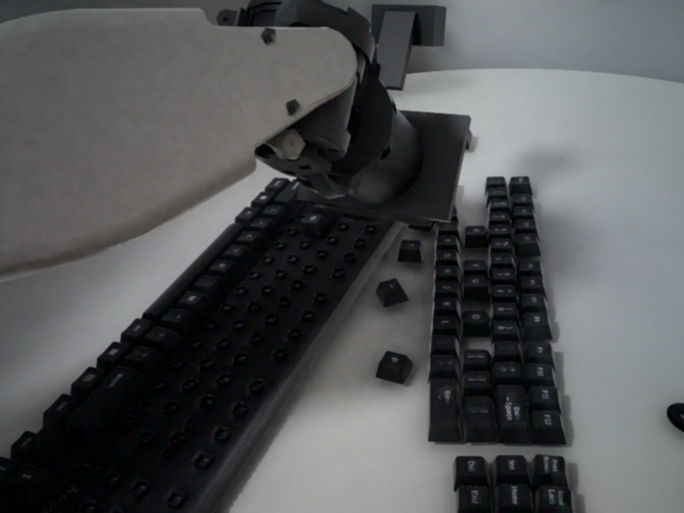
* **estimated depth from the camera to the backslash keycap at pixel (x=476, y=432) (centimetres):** 39
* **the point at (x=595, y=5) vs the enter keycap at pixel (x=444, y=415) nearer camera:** enter keycap at pixel (x=444, y=415)
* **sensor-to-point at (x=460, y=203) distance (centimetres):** 60
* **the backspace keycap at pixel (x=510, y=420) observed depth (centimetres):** 39
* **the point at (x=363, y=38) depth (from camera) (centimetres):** 33
